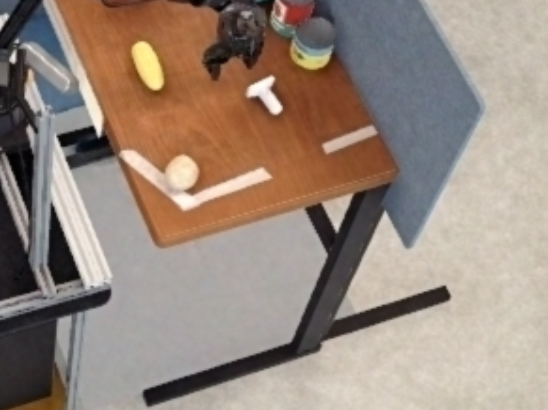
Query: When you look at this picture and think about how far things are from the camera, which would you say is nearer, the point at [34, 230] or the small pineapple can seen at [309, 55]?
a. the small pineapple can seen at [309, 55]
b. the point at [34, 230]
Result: b
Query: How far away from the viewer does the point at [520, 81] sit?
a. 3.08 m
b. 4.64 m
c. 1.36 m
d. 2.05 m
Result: a
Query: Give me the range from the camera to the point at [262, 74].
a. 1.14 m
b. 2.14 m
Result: b
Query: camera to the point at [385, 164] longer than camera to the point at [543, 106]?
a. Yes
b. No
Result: b
